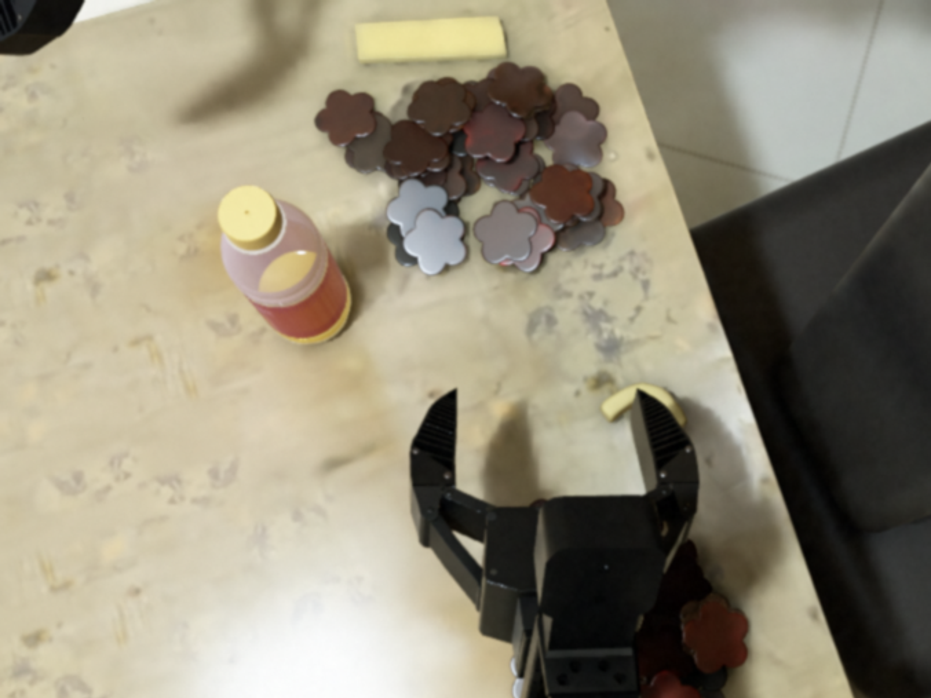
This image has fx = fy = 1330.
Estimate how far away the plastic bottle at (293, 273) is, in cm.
74.2
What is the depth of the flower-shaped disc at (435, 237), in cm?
85.2
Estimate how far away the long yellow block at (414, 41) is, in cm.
86.3
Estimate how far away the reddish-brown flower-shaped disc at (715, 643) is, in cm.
77.9
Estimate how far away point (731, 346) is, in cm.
119.3
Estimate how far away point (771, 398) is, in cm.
118.0
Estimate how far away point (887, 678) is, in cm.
114.1
